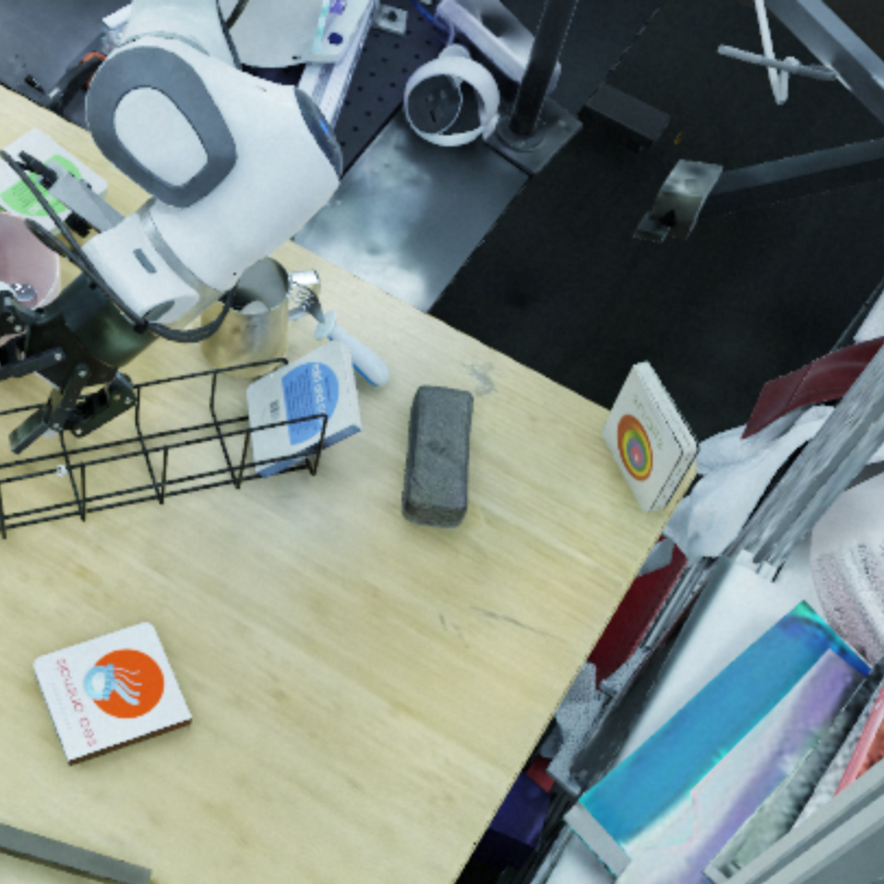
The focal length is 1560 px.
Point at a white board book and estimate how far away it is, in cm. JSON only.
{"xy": [662, 446], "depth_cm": 127.6}
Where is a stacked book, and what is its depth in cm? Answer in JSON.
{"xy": [627, 797], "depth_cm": 118.2}
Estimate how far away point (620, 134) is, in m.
2.529
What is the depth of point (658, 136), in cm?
251.6
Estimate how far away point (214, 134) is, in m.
1.046
